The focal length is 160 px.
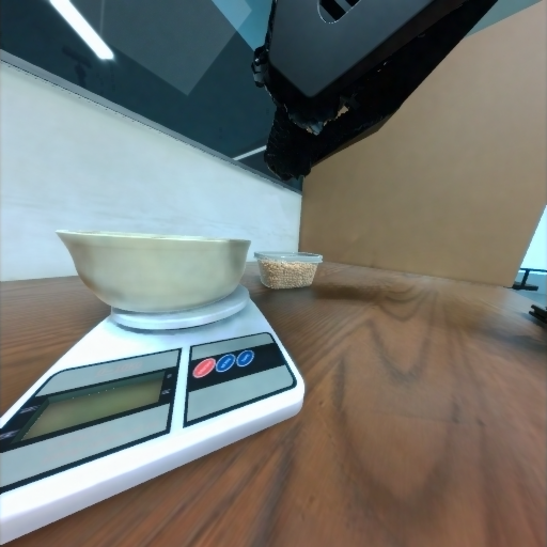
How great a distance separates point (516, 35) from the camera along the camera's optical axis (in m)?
0.456

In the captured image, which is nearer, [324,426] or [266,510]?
[266,510]

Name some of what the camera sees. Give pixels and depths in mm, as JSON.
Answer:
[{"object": "beige bowl", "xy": [173, 281], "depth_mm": 124}]

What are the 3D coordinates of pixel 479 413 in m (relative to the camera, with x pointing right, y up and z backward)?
(0.142, -0.097, -0.111)

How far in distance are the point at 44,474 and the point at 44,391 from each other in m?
0.046

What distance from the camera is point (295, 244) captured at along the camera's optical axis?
3.259 ft

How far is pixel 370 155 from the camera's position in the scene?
709mm

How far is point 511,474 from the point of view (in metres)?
0.081

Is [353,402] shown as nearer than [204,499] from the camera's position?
No

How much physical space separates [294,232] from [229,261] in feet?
2.821

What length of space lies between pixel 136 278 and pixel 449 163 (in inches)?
36.84

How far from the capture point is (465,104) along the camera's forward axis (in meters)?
0.528

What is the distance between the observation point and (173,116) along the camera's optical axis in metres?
0.469

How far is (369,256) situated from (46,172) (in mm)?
1022

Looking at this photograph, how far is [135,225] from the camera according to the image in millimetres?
424

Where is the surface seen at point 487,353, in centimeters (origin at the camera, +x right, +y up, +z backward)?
(23.8, -8.8, -17.8)

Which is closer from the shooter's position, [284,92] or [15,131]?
[284,92]

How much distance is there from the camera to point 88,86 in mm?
351
